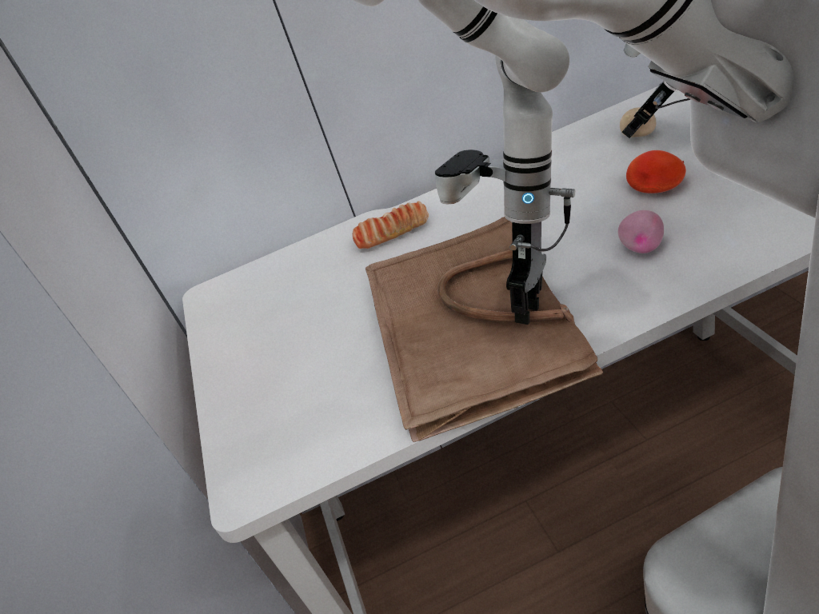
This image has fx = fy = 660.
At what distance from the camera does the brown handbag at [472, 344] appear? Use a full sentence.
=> From the viewpoint of this photo, the brown handbag at [472, 344] is 910 mm away.
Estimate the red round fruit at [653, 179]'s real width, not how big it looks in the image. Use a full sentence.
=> The true width of the red round fruit at [653, 179] is 94 mm.
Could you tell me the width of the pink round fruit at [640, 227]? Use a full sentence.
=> The estimated width of the pink round fruit at [640, 227] is 65 mm.
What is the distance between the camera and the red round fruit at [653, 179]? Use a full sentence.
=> From where the picture was taken, the red round fruit at [653, 179] is about 1076 mm away.
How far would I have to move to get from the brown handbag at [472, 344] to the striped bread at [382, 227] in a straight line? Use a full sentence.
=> A straight line from the brown handbag at [472, 344] to the striped bread at [382, 227] would be 367 mm long.
